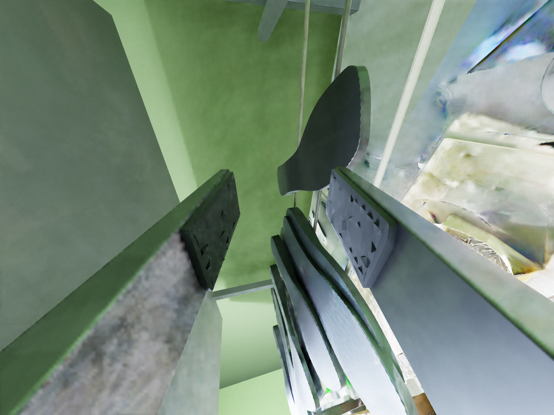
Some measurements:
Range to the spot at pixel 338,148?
14.5 cm
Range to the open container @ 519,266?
17.9 cm
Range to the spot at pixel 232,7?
53.7 cm
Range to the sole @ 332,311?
17.8 cm
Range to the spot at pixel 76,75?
28.8 cm
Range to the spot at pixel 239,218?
96.0 cm
